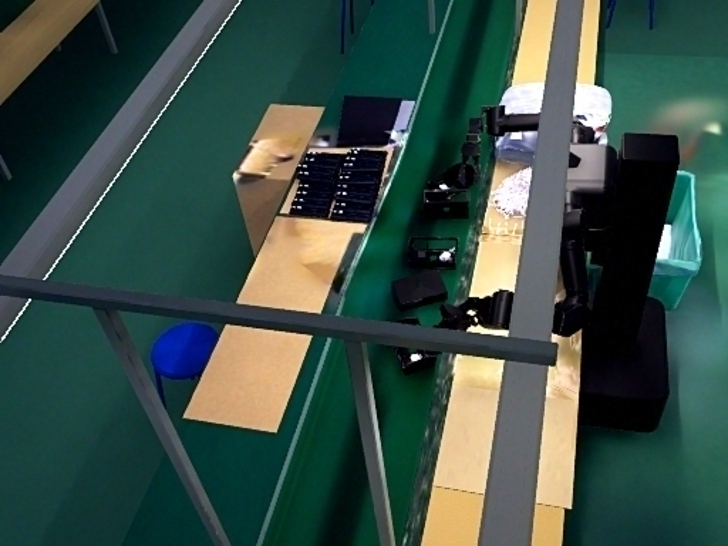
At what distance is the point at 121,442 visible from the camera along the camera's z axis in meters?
3.580

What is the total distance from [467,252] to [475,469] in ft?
3.256

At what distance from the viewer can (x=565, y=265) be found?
8.510 feet

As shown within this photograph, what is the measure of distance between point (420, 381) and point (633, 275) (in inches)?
35.48

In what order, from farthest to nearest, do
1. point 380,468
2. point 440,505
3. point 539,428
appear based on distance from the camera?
1. point 440,505
2. point 380,468
3. point 539,428

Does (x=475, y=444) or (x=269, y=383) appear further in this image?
(x=269, y=383)

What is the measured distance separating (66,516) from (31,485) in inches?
10.02

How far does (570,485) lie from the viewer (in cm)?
242.7

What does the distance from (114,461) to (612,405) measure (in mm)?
2176

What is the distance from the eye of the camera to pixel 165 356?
10.893ft

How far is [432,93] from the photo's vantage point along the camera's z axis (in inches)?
158.26

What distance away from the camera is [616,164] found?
8.837 feet

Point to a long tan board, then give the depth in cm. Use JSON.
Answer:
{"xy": [252, 373], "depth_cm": 285.7}

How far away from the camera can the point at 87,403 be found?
3757 millimetres

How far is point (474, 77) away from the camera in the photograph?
408.5 centimetres

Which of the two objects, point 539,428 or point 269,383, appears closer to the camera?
point 539,428

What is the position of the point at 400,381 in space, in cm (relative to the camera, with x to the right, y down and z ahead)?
(12.9, 38.6, 277.4)

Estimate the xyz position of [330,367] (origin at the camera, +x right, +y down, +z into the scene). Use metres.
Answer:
(-0.122, 0.344, 2.847)
